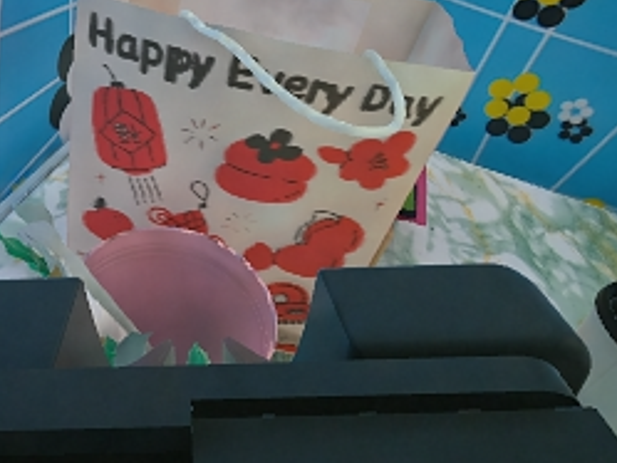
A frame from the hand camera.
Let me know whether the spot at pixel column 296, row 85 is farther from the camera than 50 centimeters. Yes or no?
no
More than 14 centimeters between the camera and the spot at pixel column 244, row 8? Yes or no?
yes
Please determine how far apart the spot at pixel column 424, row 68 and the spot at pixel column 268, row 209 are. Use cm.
about 12.3 centimeters
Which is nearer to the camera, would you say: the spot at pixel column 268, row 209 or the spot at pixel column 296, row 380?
the spot at pixel column 296, row 380
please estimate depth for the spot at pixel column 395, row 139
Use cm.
about 29.9 centimeters
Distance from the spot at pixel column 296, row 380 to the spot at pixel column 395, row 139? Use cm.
about 26.9 centimeters
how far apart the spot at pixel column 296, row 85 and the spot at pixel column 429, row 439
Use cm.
about 24.4 centimeters
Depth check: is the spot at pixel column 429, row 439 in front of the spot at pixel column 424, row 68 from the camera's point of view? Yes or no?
yes
